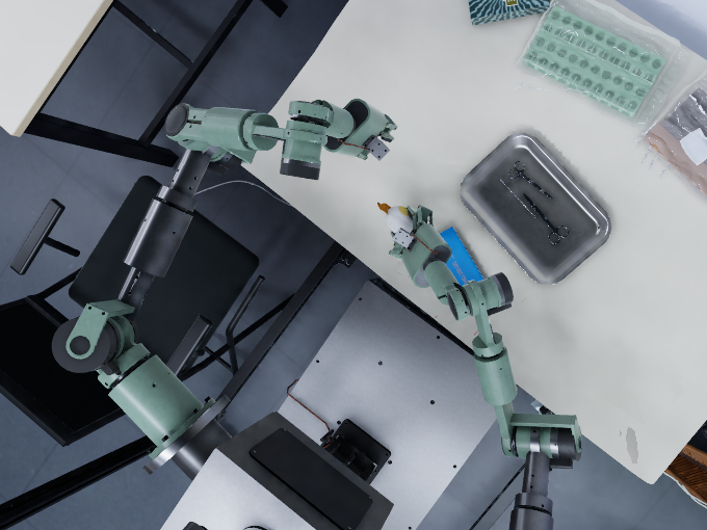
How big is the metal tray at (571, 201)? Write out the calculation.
True size ≈ 30.9 cm
Opposite edges: (486, 156), (583, 261)
Apparent size = √((583 - 486)² + (261 - 156)²) = 143 px
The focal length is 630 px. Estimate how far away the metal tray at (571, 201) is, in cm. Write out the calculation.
Distance from the camera = focal length · true size / apparent size = 630 · 30.9 / 143 = 136.1 cm
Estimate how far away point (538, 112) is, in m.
1.391
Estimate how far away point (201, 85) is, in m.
2.352
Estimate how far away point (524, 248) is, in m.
1.396
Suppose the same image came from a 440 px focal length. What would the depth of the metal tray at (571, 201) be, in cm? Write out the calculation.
Distance from the camera = focal length · true size / apparent size = 440 · 30.9 / 143 = 95.1 cm
